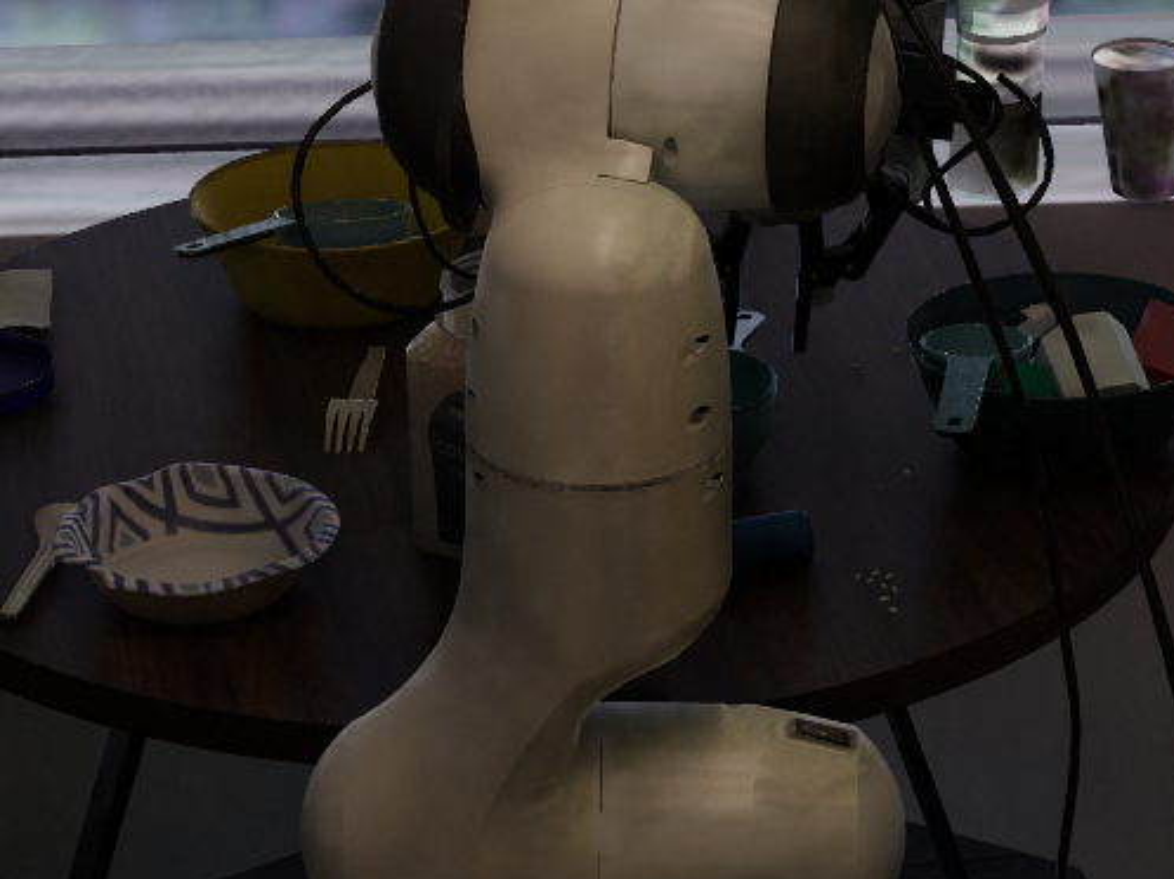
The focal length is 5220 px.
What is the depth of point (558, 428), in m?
2.082
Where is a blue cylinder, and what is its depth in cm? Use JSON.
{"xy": [759, 556], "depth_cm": 275.4}
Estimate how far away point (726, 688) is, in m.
2.655
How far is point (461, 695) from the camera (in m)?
2.160
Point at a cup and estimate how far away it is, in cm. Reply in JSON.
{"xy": [1130, 83], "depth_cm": 368.3}
